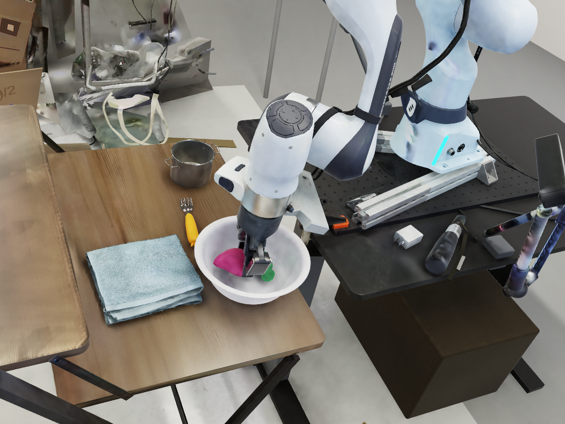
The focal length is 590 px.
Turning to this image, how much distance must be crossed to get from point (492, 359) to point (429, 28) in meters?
0.979

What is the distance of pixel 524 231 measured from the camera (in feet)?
4.353

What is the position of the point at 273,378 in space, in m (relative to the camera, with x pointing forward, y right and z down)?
(1.032, -0.016, 0.291)

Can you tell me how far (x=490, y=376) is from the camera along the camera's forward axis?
1.775 m

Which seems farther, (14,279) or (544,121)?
(544,121)

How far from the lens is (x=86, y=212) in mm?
1161

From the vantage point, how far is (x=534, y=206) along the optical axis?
1.411m

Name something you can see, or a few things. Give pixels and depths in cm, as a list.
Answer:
- black cylinder (434,259): 113.8 cm
- white charger (415,237): 120.9 cm
- metal pot (185,158): 133.1 cm
- light blue towel (118,276): 102.2 cm
- pink toy (235,261): 106.5 cm
- fork (192,225): 116.3 cm

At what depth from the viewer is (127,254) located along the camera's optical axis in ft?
3.496

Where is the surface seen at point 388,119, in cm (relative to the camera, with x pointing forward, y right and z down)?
(161.5, 28.9, -25.1)

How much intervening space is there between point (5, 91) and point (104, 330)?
1731 mm

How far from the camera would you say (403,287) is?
1.129 m

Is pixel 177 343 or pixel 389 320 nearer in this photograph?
pixel 177 343

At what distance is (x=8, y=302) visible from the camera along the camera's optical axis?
80.8 centimetres

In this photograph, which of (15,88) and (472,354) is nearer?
(472,354)

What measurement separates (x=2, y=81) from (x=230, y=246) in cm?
161.4

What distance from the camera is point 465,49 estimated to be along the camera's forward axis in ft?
4.039

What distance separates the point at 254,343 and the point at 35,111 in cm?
64.3
